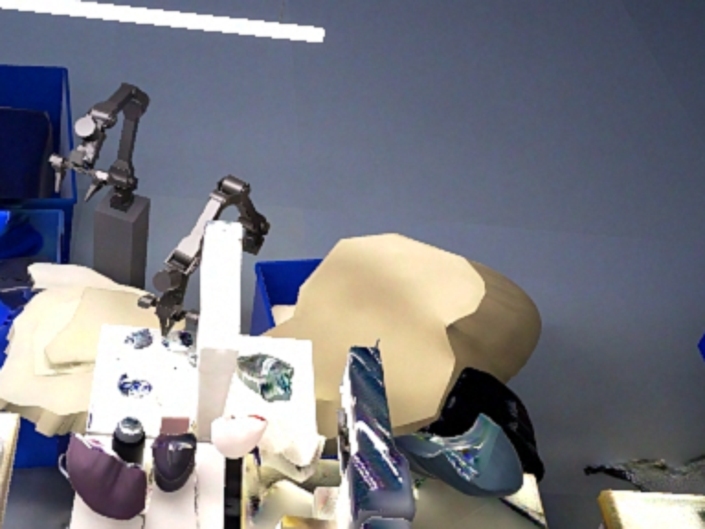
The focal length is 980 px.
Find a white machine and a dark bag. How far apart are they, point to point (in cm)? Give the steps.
White machine: pixel (213, 371), depth ≈ 243.4 cm
Dark bag: pixel (173, 478), depth ≈ 235.8 cm
Offset in the image plane ≈ 26.4 cm
Depth offset = 243.4 − 235.8 = 7.6 cm
Straight-line distance = √(offset in the image plane² + depth offset²) = √(26.4² + 7.6²) = 27.5 cm
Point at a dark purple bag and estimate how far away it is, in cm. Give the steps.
Position in the image: (109, 478)
Opposite edges: (88, 505), (117, 454)
Apparent span = √((117 − 88)² + (505 − 454)²) = 59 px
Real span ≈ 14.4 cm
Depth = focal length × real span / apparent span = 980 × 14.4 / 59 = 239.2 cm
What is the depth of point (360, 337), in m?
3.32
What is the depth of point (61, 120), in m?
4.41
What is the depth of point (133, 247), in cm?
330.1
